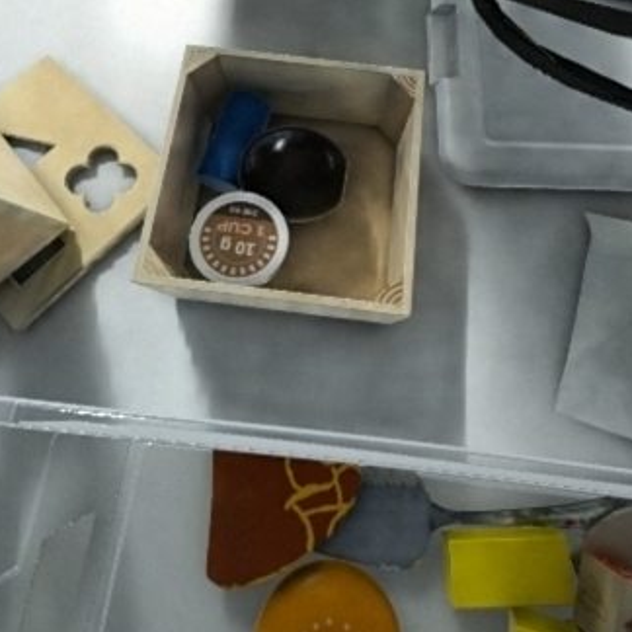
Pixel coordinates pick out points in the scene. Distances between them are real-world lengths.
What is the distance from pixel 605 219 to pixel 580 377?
10.0 centimetres

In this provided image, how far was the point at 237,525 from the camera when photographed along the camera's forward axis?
254 millimetres

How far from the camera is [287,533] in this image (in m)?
0.252

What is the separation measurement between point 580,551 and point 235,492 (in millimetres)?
177

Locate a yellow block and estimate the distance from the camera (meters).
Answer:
(533, 556), 0.249 meters

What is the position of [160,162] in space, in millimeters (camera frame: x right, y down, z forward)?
(-77, -80, 217)

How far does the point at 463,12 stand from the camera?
0.270 metres

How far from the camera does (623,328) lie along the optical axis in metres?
0.262

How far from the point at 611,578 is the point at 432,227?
7.38 inches

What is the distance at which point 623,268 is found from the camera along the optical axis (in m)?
0.264

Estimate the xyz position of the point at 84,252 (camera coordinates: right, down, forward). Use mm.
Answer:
(-137, -43, 272)

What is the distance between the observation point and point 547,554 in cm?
24.9

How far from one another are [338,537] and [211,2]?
13.65 inches

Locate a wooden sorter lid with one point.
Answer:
(32, 106)

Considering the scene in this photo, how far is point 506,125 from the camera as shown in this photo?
0.269 meters

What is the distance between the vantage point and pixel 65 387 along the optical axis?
27.4cm
